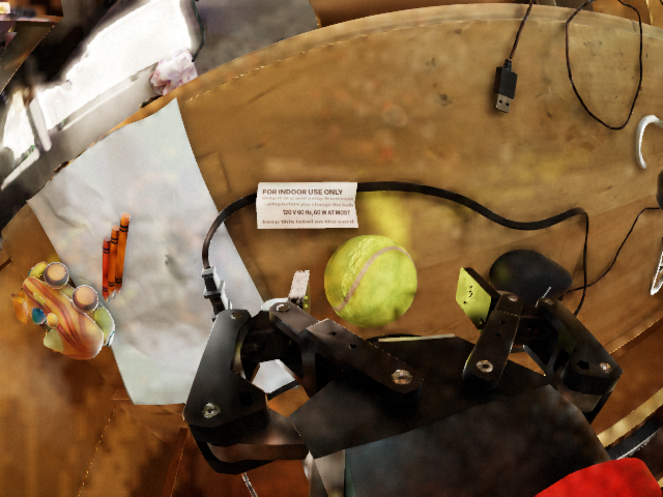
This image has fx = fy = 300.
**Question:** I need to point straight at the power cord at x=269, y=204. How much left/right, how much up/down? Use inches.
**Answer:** 2.6 to the left and 1.6 up

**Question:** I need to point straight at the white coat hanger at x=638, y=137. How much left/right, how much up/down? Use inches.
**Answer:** 10.5 to the right and 4.8 up

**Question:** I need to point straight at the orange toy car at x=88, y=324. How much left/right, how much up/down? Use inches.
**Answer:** 10.7 to the left and 2.8 down

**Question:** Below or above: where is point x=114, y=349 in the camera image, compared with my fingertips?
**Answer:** below

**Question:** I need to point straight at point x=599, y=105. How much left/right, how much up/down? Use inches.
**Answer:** 7.8 to the right and 5.3 up

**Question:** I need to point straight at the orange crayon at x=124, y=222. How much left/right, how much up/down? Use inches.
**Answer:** 7.6 to the left and 1.1 up

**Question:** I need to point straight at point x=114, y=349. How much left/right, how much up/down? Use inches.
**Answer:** 11.2 to the left and 5.1 down

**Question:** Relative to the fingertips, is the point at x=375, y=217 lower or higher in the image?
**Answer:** higher

